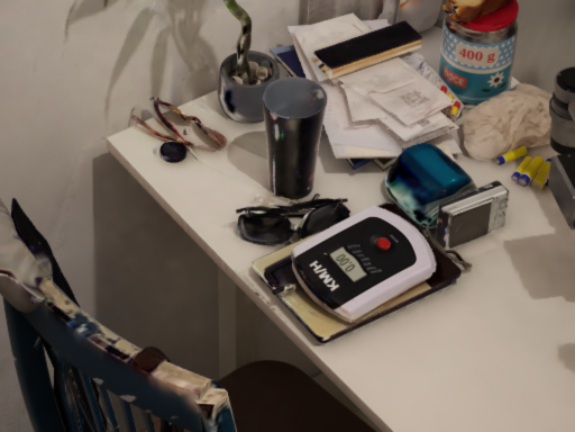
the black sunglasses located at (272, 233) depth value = 8 feet
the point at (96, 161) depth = 8 feet
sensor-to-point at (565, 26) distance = 10 feet
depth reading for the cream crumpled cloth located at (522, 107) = 8 feet
